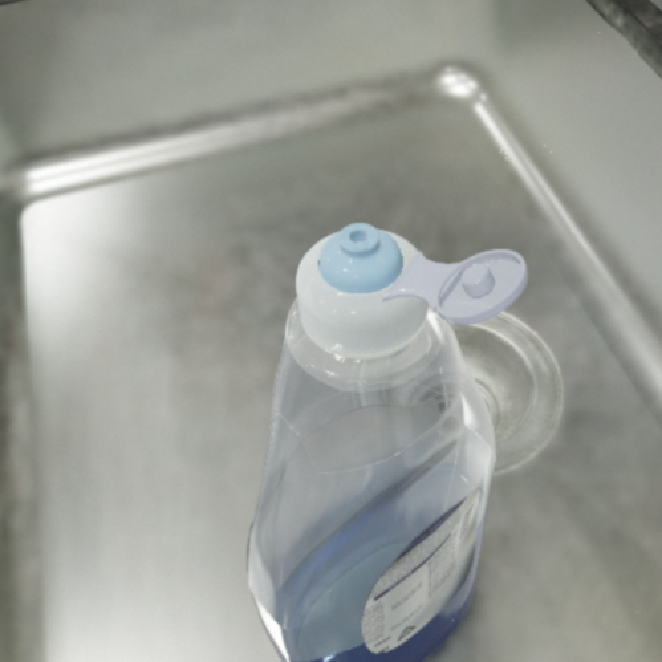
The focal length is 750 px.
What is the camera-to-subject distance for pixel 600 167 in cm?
44.8

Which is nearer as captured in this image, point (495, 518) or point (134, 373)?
point (495, 518)

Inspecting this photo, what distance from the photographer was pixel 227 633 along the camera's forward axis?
350 mm

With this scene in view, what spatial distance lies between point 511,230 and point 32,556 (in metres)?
0.343

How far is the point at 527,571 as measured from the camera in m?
0.361

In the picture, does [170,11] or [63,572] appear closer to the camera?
[63,572]

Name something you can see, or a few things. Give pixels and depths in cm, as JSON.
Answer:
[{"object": "bottle", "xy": [388, 552], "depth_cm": 22.9}]

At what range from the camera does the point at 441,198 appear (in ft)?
1.696

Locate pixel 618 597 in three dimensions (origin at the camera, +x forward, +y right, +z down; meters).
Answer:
(0.350, 0.134, 0.125)

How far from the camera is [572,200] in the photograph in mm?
483

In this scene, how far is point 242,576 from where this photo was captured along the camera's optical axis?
0.366 metres

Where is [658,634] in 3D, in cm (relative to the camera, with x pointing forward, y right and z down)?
(33.8, 14.8, 13.7)

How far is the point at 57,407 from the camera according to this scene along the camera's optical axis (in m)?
0.429

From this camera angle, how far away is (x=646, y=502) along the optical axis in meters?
0.377

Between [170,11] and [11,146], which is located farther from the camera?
[11,146]

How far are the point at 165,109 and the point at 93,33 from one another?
0.071m

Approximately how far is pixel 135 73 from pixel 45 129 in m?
0.076

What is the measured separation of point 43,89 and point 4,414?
225mm
